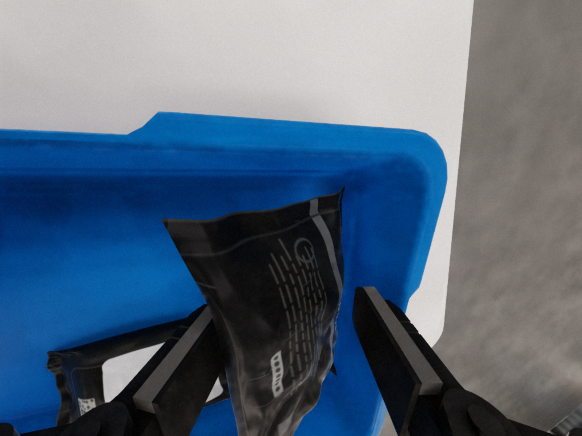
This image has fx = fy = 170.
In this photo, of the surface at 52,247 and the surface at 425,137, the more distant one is the surface at 52,247.
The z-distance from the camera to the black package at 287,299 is 6 cm.
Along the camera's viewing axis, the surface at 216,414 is 15 cm out.
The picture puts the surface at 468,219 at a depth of 138 cm.
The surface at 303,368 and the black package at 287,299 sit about 3 cm from each other.
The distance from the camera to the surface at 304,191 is 14 cm.
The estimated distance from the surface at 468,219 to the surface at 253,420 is 194 cm.
